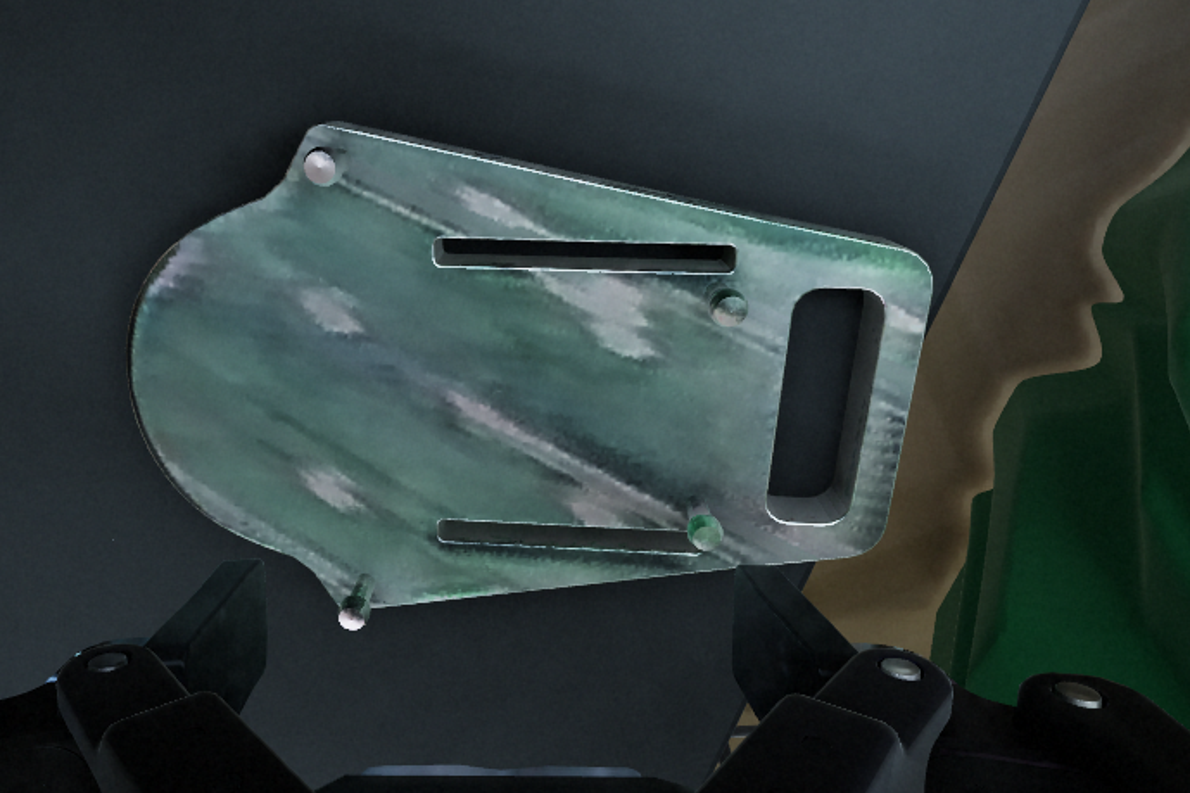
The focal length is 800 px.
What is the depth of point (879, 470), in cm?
28.4
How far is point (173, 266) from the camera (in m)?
0.280
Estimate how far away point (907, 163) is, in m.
0.271
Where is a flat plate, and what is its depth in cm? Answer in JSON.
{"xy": [560, 420], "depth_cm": 28.8}
